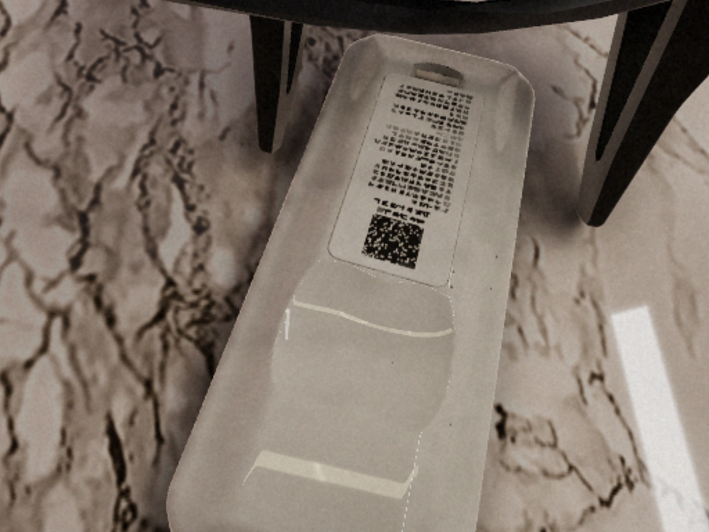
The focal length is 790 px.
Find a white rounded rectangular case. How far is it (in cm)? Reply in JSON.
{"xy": [388, 442], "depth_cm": 13.0}
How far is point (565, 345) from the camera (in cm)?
17.0
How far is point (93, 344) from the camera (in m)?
0.16
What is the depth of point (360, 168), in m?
0.17
